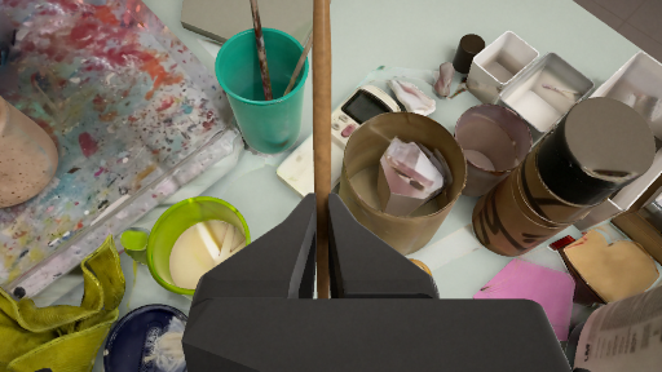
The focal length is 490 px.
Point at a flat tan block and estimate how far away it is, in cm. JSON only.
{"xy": [600, 278], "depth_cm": 50.1}
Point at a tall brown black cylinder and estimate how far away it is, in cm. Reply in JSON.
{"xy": [583, 150], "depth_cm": 33.9}
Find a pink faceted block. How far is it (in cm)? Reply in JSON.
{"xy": [400, 186], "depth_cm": 48.7}
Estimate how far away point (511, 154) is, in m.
0.515
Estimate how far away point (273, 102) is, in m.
0.439
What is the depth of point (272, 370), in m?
0.089
